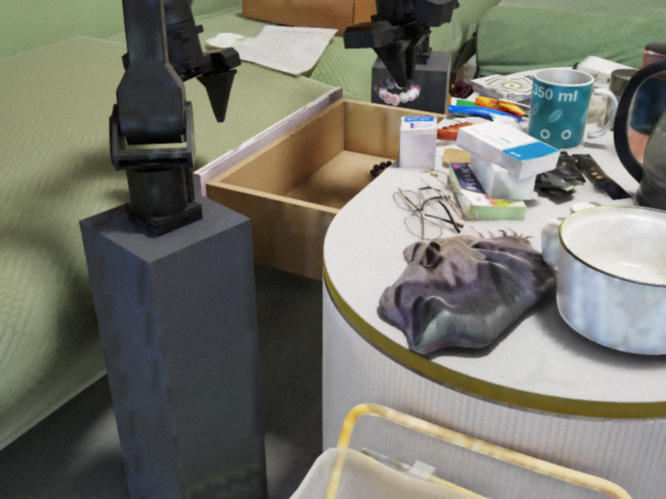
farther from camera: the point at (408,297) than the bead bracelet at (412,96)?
no

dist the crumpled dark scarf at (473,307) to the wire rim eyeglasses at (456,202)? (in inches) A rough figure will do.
approximately 10 inches

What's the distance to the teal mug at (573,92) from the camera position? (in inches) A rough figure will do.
approximately 40 inches

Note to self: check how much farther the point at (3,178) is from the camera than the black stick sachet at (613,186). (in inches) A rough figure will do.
approximately 8 inches

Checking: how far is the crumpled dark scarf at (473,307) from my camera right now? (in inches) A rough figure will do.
approximately 26 inches

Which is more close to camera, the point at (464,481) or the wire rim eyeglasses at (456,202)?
the point at (464,481)

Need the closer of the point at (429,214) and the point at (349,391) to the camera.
the point at (349,391)

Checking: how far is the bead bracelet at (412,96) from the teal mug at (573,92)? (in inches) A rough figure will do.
approximately 8 inches

